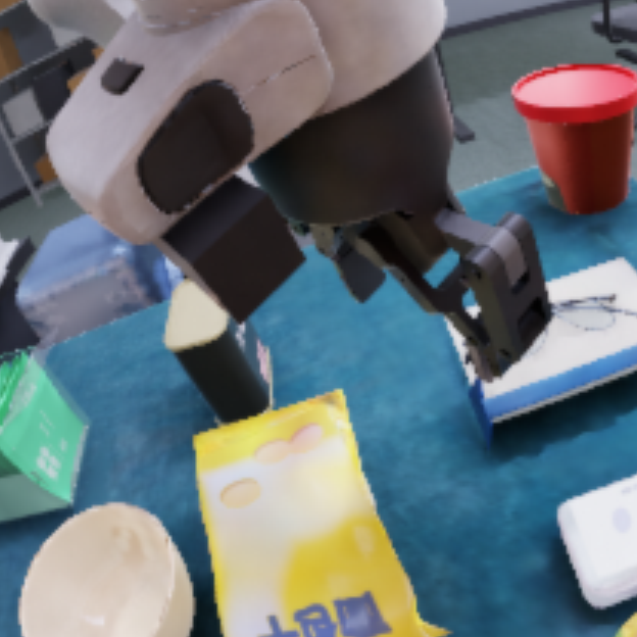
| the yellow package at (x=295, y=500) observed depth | 11.7 inches. |
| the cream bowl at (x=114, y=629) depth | 12.9 inches. |
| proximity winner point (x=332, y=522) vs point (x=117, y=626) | Point (x=332, y=522). |
